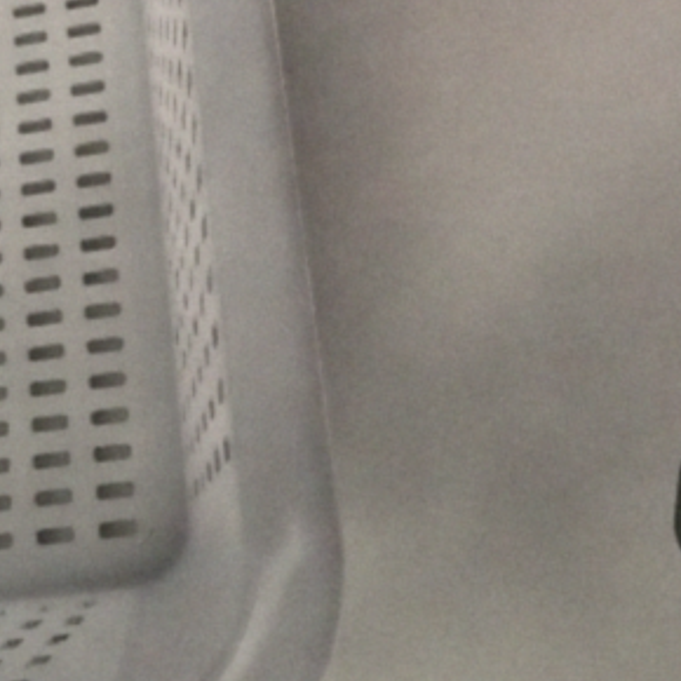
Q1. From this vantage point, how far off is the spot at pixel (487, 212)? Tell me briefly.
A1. It's about 274 millimetres away.

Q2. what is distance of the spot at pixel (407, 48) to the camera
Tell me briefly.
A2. 285 millimetres from the camera.

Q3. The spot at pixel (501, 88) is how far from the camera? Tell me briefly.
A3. Somewhere near 282 millimetres.

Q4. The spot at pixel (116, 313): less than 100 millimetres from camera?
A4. No

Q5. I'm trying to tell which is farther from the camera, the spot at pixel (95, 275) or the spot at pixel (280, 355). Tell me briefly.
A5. Farther: the spot at pixel (95, 275)

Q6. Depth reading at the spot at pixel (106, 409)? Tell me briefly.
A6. About 262 millimetres from the camera.

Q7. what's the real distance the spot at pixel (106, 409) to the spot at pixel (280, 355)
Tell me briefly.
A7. 123 millimetres or so.

